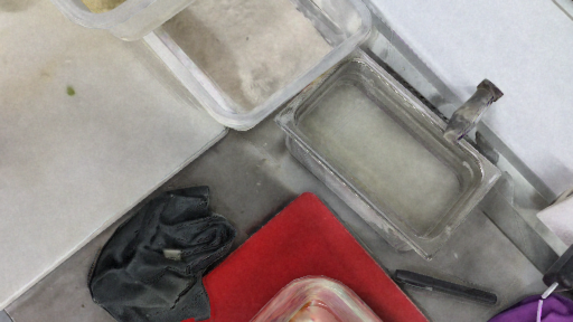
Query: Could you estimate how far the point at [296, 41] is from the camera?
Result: ~881 millimetres
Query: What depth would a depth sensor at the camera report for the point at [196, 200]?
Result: ~788 millimetres
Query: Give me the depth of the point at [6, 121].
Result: ~783 millimetres
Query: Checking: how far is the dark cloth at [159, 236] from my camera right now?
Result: ~765 millimetres
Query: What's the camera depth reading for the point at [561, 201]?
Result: ~707 millimetres
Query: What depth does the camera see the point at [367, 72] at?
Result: ~809 millimetres
